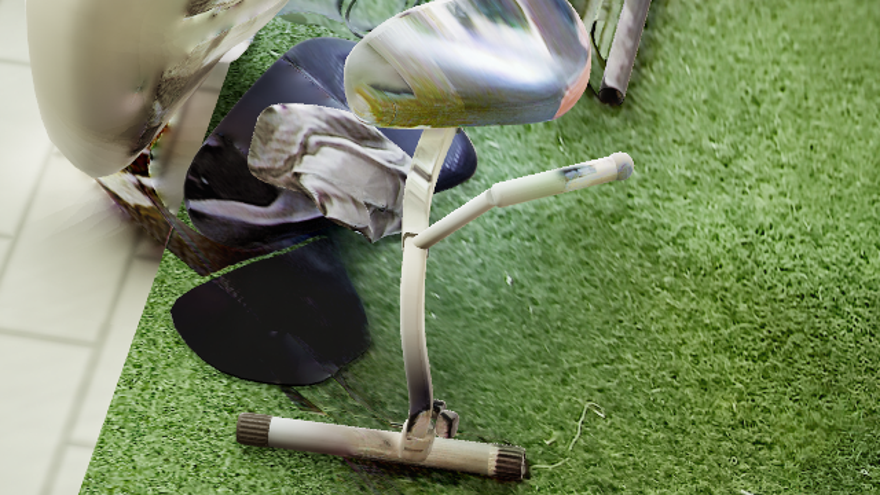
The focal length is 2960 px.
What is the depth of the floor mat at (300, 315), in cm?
491.0
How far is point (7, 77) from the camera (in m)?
5.171
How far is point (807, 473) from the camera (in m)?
4.589
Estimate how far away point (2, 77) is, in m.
5.171
